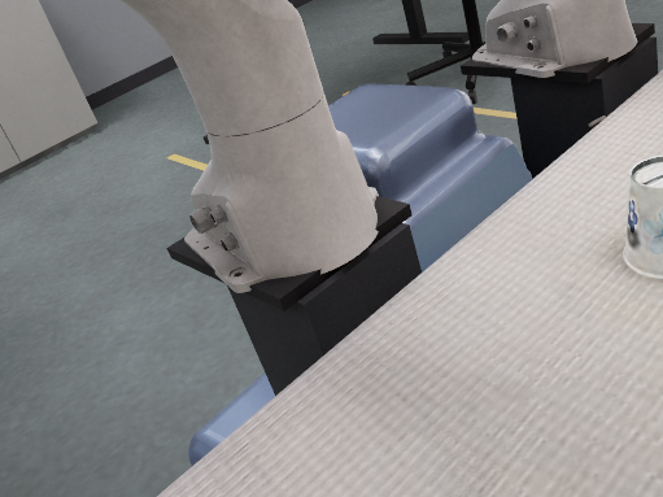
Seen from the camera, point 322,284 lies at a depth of 65.5cm.
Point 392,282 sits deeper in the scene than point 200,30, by 14.9cm.
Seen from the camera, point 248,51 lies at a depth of 56.8cm.
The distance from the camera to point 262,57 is 57.4cm.
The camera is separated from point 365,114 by 92.9cm.
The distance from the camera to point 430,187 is 87.2cm.
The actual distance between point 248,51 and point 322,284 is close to 21.4cm.
